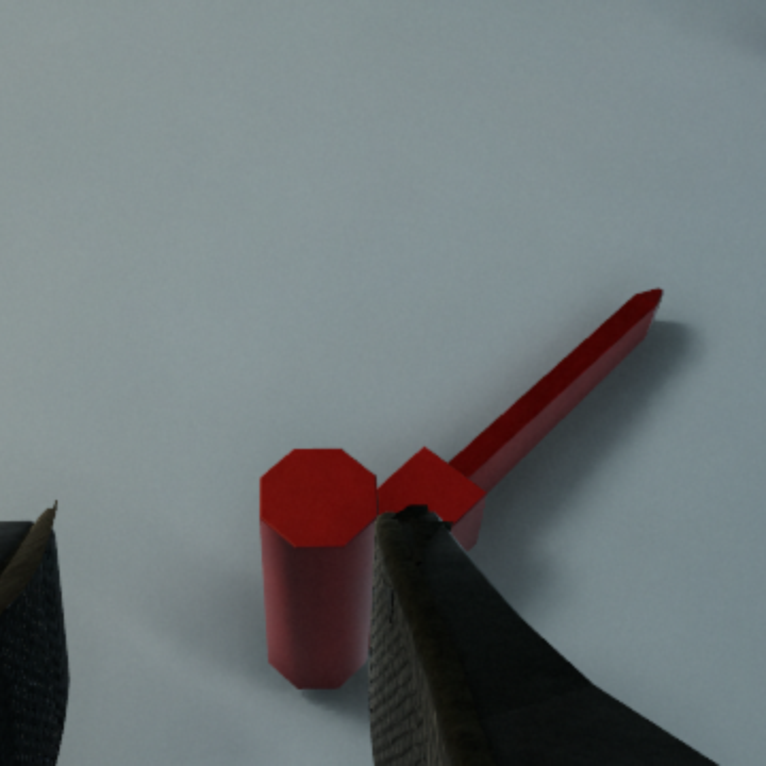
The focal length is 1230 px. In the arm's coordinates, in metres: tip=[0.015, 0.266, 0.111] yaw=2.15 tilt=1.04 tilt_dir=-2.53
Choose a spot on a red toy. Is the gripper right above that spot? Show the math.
Red toy: at (307, 560)
Going straight down, the gripper lands: below the image
Offset right in the image ≈ 0.005 m
Offset up in the image ≈ 0.013 m
Image right, in the arm's axes = (cos(yaw), sin(yaw)) = (cos(2.15), sin(2.15)) = (-0.547, 0.837)
Image up, in the arm's axes = (-sin(yaw), cos(yaw)) = (-0.837, -0.547)
Move = offset right · image right + offset up · image up = 0.005 · (-0.547, 0.837) + 0.013 · (-0.837, -0.547) = (-0.014, -0.003) m
Goal = tip + move = (0.015, 0.266) + (-0.014, -0.003) = (0.001, 0.263) m
Distance to move = √((-0.014)² + (-0.003)²) = 0.014 m
Lined up (within 0.02 m)? 0.014 < 0.02, so yes
